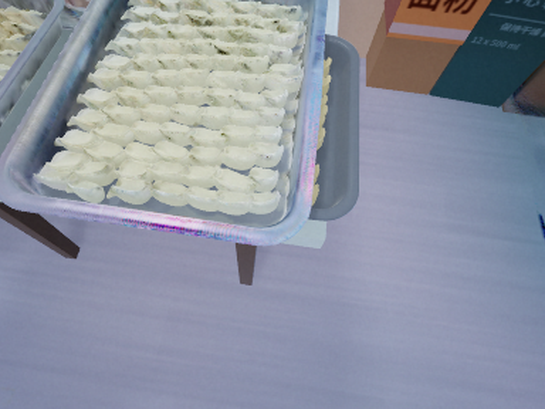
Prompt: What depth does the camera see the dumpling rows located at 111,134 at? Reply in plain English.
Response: 0.358 m, roughly.

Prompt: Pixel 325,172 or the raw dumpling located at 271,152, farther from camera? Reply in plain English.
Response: That would be pixel 325,172.

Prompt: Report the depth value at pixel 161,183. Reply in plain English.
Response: Maybe 0.345 m.

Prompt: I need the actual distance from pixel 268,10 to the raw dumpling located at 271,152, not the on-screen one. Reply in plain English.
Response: About 0.235 m apart.

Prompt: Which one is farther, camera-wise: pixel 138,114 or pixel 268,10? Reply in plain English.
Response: Pixel 268,10 lies farther out.

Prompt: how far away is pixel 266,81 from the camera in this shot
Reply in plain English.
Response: Roughly 0.420 m.

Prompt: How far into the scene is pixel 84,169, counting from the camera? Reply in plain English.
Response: 0.338 m or so.

